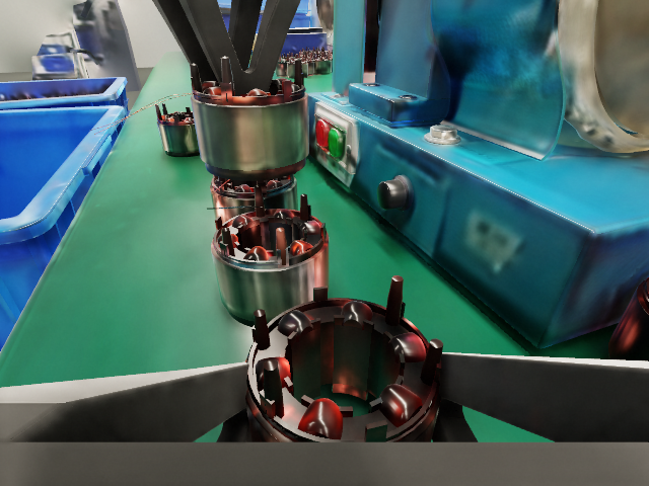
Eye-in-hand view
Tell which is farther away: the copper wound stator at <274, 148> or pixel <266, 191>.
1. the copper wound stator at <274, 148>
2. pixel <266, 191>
2. pixel <266, 191>
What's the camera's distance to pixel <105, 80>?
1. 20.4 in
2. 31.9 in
2. 31.9 in
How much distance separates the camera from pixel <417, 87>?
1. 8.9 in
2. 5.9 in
1. 8.9 in
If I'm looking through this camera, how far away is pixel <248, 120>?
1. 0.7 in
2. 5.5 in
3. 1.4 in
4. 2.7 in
2. 5.5 in
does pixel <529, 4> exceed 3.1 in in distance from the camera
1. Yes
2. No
1. Yes
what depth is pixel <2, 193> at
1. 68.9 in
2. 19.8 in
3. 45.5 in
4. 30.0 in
2. 19.8 in
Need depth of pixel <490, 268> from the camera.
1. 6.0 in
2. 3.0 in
1. 6.0 in
